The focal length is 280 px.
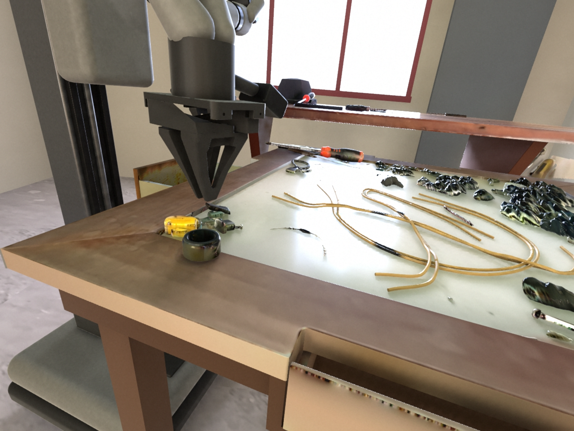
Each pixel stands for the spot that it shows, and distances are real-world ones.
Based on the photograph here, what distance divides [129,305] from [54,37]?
1.863 ft

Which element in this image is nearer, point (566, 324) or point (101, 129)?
point (566, 324)

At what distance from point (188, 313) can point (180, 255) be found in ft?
0.263

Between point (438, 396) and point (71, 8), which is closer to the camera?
point (438, 396)

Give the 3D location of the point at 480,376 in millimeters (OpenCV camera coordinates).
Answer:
(116, 97, 171)

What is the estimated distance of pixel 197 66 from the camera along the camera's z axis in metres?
0.232

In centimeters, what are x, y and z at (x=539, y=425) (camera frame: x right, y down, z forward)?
(14.3, 11.9, 16.1)

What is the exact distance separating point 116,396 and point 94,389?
45.3 centimetres

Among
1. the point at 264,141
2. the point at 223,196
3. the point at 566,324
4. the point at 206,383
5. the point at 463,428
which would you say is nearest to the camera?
the point at 463,428

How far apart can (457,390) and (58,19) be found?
740mm

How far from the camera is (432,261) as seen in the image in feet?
0.986

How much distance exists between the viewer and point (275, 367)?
0.180 meters

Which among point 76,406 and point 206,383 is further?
point 206,383

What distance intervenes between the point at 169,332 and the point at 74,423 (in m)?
0.785

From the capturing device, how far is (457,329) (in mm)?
206

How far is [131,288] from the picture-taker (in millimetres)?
220

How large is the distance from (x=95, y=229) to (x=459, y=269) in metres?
0.384

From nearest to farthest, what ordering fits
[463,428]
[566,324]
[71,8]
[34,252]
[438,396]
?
1. [463,428]
2. [438,396]
3. [566,324]
4. [34,252]
5. [71,8]

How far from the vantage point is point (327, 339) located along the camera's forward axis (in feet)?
0.635

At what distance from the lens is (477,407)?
0.563 feet

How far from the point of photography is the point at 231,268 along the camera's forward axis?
255 millimetres

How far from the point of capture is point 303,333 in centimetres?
19.7

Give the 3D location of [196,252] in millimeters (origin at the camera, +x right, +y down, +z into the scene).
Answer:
(-81, 34, 255)
